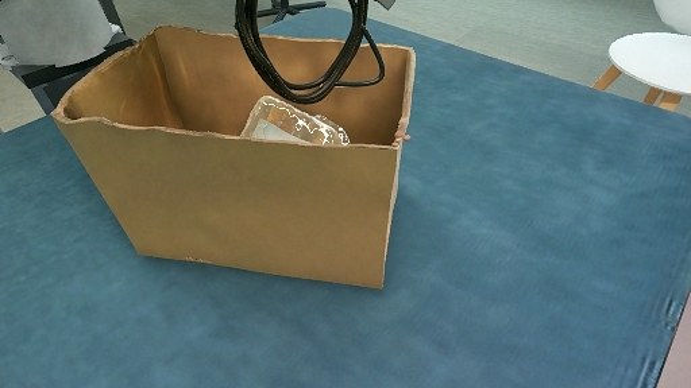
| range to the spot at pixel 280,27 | 754 mm |
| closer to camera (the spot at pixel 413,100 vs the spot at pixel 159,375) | The spot at pixel 159,375 |
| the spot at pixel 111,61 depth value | 317 mm |
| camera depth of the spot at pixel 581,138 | 493 mm |
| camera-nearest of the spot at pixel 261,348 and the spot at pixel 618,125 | The spot at pixel 261,348 |
